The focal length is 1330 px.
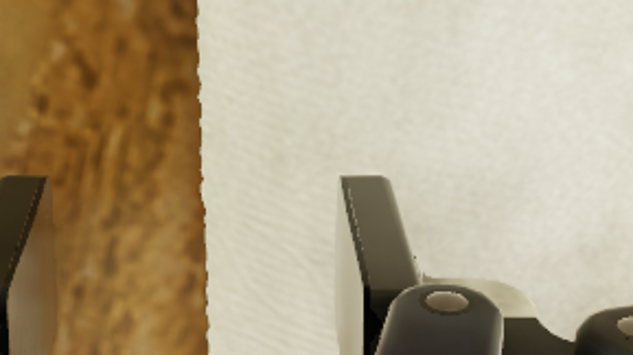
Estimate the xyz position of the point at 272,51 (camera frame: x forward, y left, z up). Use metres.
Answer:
(0.188, 0.006, 0.018)

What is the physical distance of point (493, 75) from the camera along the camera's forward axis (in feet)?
0.625

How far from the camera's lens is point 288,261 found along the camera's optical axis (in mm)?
202

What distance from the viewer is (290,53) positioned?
0.616 ft

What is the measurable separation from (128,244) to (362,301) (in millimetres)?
69

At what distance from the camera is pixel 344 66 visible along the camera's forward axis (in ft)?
0.615

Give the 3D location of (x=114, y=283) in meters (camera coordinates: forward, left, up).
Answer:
(0.210, 0.032, -0.017)

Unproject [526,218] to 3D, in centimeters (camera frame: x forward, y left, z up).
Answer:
(20.3, -3.1, -0.6)

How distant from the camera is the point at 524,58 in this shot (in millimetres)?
190

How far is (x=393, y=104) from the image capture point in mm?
190

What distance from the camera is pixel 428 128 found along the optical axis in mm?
192

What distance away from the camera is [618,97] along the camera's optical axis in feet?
0.641

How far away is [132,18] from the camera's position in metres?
0.193
